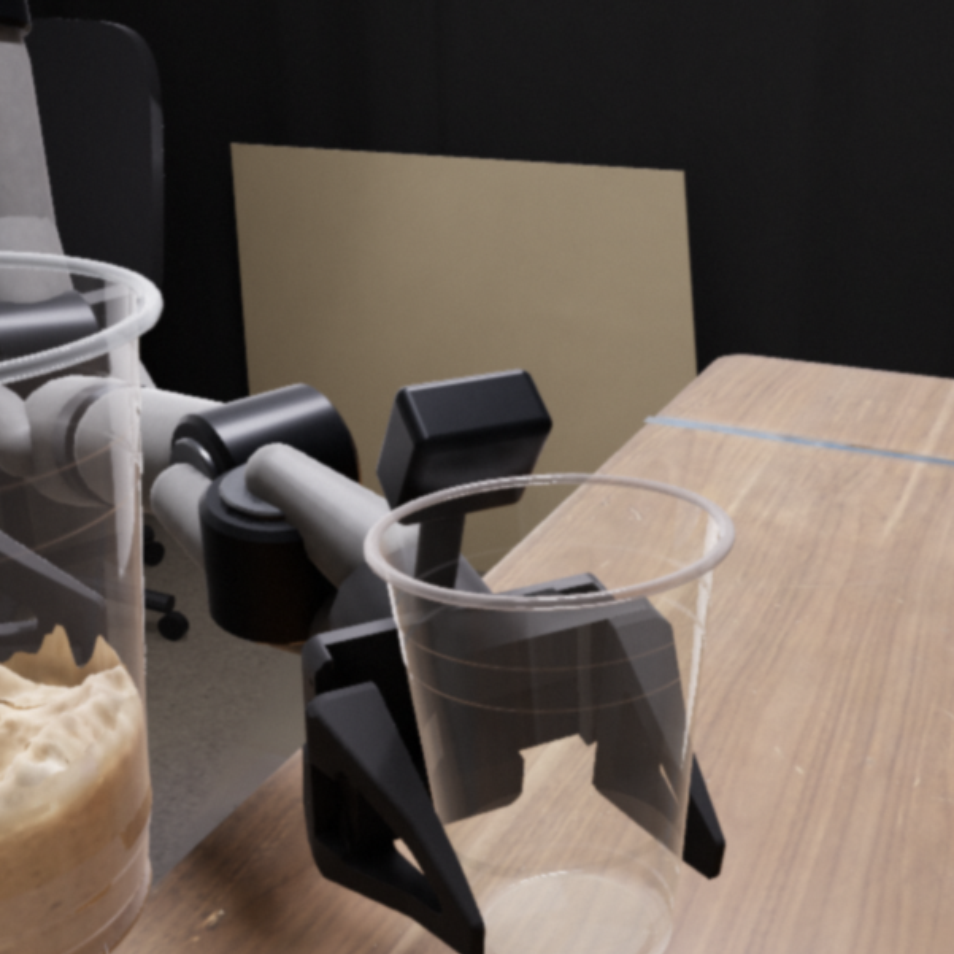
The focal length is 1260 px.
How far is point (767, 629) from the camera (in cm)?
71.5
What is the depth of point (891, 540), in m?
0.824
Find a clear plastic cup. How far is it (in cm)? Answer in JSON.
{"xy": [575, 723], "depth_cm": 29.8}
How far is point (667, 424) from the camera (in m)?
1.028
